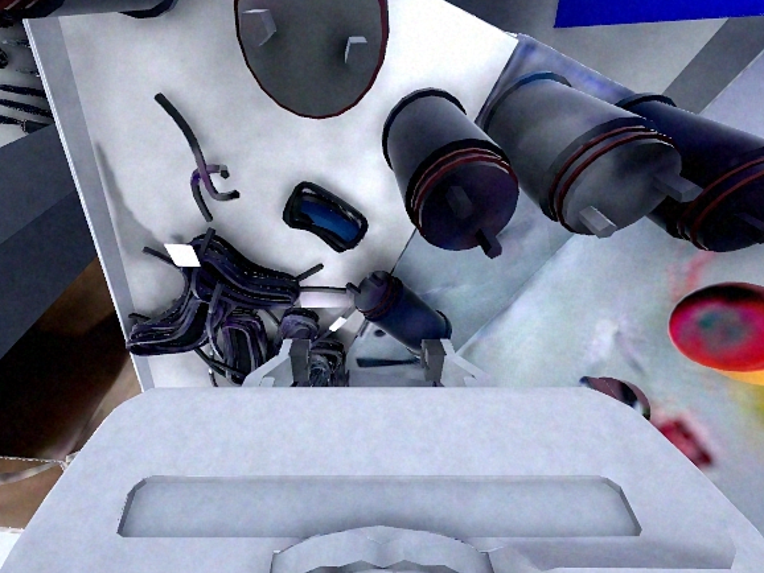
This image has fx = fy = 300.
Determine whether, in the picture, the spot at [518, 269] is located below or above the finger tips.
above
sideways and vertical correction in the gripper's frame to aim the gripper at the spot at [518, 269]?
12.8cm to the right, then 1.4cm up
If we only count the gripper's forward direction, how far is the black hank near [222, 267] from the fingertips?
4.6cm
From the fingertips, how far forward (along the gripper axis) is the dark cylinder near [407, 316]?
4.9cm
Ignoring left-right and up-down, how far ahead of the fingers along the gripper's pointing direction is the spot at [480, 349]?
9.0cm
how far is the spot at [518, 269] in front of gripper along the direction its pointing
8.5cm
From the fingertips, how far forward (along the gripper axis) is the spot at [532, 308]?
6.7cm
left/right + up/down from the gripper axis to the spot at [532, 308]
13.6cm to the right, then 1.2cm down
